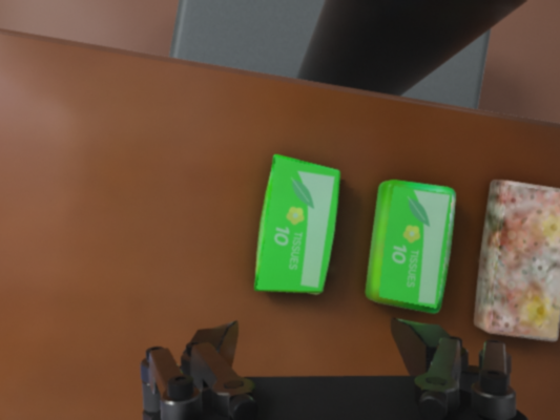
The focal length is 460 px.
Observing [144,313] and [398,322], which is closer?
[398,322]

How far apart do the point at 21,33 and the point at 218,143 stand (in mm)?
143

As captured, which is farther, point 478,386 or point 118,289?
point 118,289

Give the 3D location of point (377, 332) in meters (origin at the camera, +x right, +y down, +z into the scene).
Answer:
(0.067, 0.084, 0.313)

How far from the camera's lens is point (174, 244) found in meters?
0.304

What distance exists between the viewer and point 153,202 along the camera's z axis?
30.3 cm

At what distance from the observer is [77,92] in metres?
0.300

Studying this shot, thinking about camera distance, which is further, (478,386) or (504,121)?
(504,121)

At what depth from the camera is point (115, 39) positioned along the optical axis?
1.040 metres

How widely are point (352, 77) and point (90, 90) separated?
0.810 feet

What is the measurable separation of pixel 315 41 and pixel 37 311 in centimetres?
36.4

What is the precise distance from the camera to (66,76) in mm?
299

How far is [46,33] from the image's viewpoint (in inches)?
40.48

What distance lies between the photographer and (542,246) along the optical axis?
303 millimetres

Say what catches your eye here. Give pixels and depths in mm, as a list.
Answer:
- green tissue pack (281,237): 290 mm
- floral rectangular box (519,228): 302 mm

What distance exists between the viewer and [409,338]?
0.188 metres

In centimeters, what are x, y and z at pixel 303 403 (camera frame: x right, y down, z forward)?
(0.6, 5.1, 12.0)

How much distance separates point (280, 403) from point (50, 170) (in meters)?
0.243
